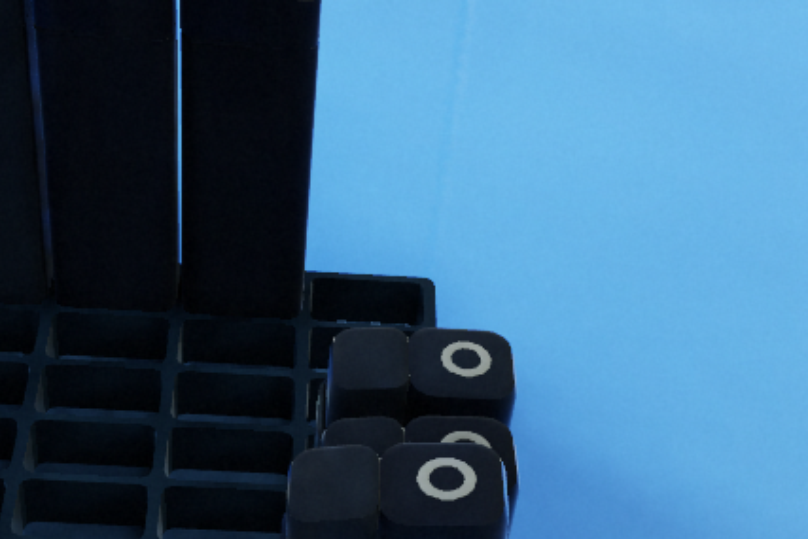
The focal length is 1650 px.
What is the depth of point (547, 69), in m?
0.35
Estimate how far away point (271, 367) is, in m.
0.28
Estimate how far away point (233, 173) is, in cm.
25.3
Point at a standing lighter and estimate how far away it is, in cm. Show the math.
Position in the image: (110, 67)
Edge pixels: (43, 156), (177, 155)
Span in pixels = sqrt((177 - 43)^2 + (156 - 155)^2) = 134 px
True span: about 2.0 cm
Distance from the camera = focal length * true span / span in pixels = 1650 * 2.0 / 134 = 24.6 cm
